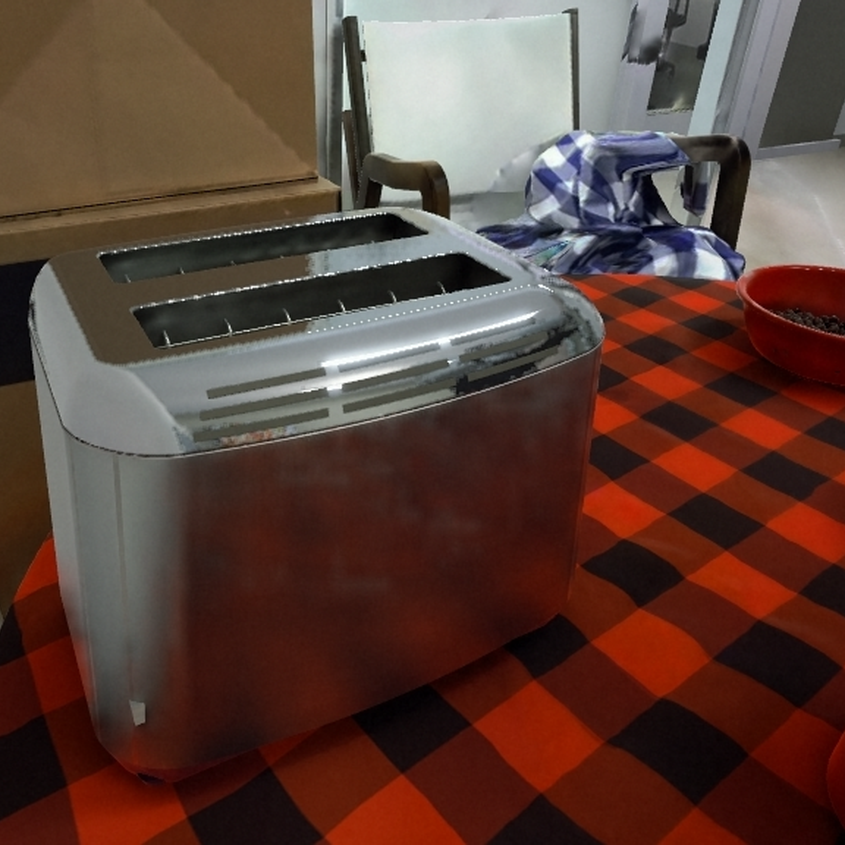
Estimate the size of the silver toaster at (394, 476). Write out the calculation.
Real size: about 20.8 cm
Edges: (52, 526), (589, 449)
Apparent size = sqrt((589 - 52)^2 + (526 - 449)^2) = 542 px
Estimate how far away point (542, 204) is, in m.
1.274
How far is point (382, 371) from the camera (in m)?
0.241
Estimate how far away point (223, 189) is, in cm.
97.4
